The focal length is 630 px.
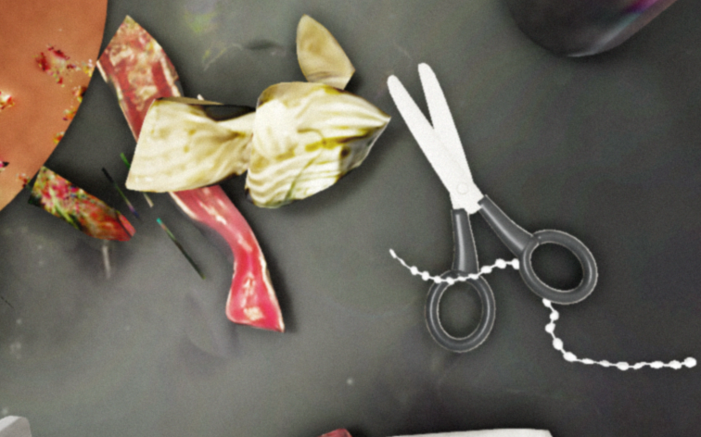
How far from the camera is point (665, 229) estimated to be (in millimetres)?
287

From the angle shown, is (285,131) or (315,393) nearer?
(285,131)

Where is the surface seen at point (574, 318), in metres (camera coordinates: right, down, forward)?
(0.101, 0.045, 0.284)

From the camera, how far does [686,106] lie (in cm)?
29.4

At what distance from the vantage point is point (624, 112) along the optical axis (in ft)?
0.97

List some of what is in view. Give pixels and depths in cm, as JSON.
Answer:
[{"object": "white bead string", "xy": [549, 328], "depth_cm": 28.1}, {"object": "black handled scissors", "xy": [460, 180], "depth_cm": 28.8}, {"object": "gold striped ribbon bow", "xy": [326, 128], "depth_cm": 26.5}]

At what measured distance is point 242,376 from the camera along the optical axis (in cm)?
28.5

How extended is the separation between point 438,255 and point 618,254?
0.271 ft

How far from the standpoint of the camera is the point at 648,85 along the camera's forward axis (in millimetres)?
296

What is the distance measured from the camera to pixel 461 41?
30.1cm

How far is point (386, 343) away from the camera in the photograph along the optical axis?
285 mm

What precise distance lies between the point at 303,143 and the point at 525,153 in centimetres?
10.7

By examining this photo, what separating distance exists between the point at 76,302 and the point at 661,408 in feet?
0.88

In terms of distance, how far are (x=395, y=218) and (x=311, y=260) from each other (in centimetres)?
4.4

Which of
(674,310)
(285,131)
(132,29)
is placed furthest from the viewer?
(132,29)

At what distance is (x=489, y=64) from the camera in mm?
300

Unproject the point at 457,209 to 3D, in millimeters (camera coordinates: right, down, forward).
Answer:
(49, -4, 286)

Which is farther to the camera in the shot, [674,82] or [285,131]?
[674,82]
